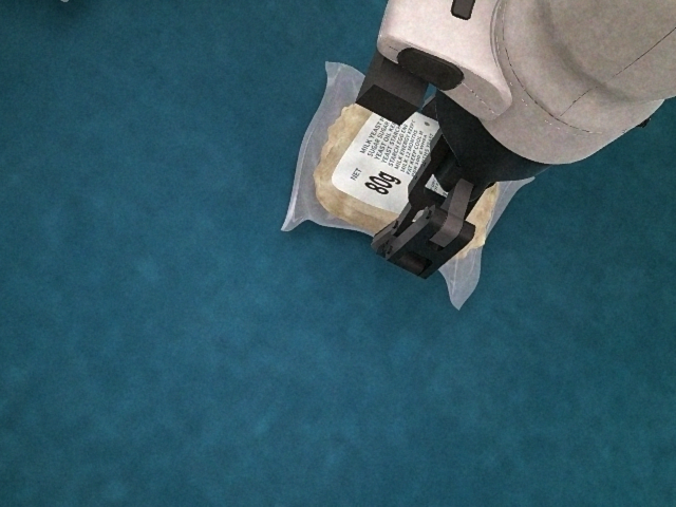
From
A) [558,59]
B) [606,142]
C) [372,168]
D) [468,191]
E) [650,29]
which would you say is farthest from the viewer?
[372,168]

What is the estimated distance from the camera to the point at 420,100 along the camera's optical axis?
75.1cm

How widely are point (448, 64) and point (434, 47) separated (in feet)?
0.034

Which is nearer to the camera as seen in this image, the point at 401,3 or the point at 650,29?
the point at 650,29

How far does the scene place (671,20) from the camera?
630 mm

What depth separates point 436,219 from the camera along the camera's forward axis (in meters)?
0.804

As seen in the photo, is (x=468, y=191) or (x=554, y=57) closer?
(x=554, y=57)

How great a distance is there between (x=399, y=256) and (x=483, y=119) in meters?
0.112

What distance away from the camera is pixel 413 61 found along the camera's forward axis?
74.0 cm

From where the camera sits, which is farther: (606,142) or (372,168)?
(372,168)

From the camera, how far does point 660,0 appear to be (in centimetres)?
62.6

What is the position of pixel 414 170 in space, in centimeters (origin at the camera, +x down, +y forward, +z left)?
(-4.7, 90.0, -4.3)

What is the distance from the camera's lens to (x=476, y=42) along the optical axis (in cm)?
73.0

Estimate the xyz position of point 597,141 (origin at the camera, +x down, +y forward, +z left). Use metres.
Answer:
(-0.052, 0.738, -0.120)

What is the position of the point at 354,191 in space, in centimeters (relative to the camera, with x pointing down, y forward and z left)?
(-3.5, 88.9, -0.9)

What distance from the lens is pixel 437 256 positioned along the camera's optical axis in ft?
2.717

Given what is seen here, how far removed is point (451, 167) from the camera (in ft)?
2.678

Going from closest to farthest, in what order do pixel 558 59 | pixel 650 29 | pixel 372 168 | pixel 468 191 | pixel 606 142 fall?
pixel 650 29
pixel 558 59
pixel 606 142
pixel 468 191
pixel 372 168

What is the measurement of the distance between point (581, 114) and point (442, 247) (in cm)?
13.8

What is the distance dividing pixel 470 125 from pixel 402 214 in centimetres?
9.6

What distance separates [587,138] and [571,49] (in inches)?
2.65

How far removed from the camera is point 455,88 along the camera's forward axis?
74.5 centimetres

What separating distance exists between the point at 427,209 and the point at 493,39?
0.120 meters
